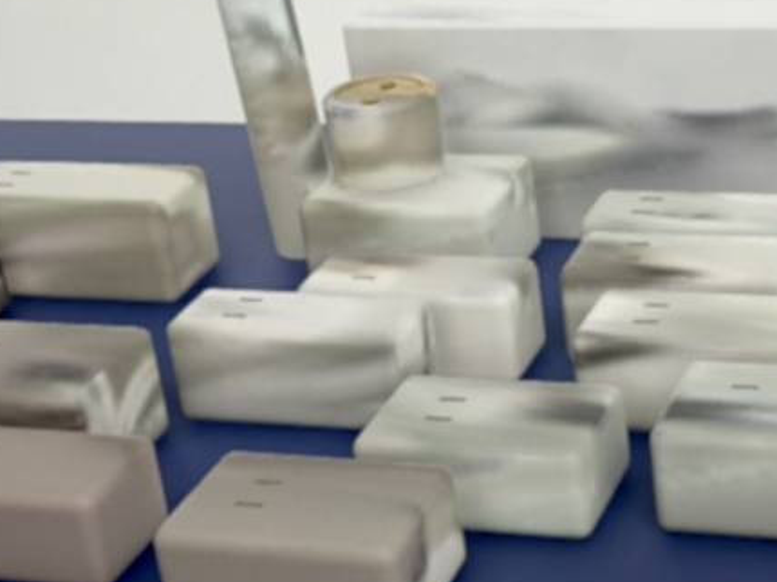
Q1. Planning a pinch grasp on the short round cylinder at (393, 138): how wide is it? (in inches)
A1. ~1.4 in.

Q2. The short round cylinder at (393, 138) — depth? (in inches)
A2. ~23.9 in.

